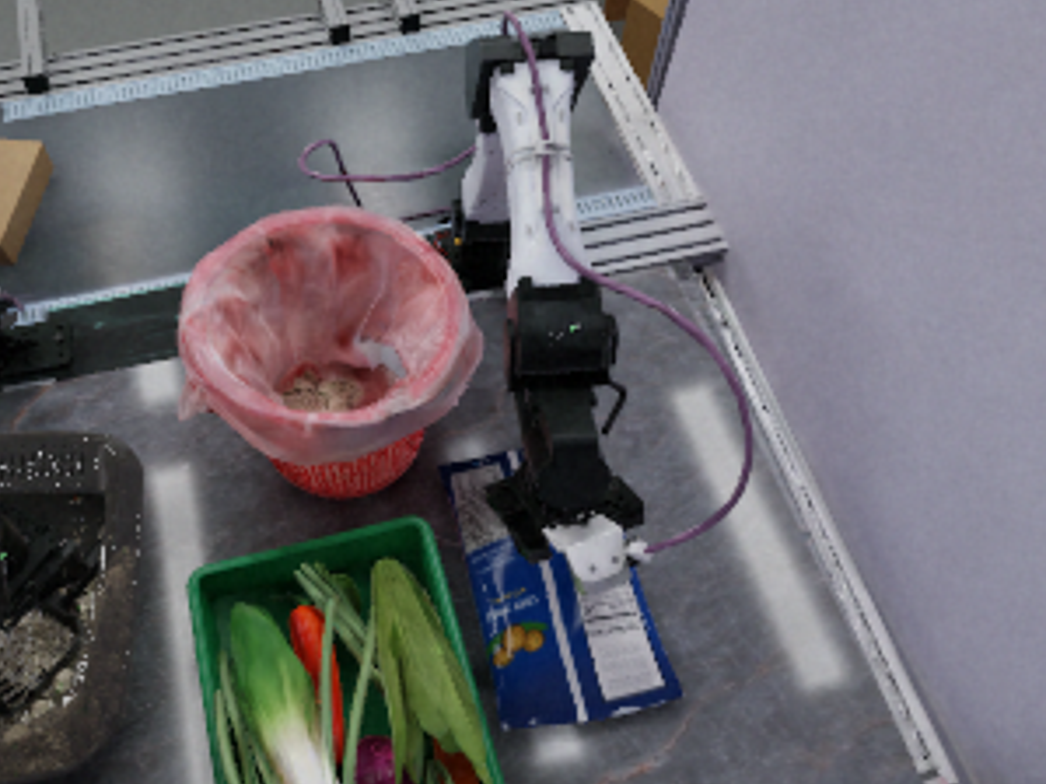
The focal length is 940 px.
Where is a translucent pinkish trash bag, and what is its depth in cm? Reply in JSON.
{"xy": [351, 292], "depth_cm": 98.7}
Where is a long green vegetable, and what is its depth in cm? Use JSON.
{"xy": [418, 684], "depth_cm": 82.9}
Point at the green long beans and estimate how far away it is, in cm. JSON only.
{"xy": [341, 607], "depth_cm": 91.9}
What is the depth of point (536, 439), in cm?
73.3
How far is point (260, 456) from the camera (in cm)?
106.1
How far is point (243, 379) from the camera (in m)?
0.895
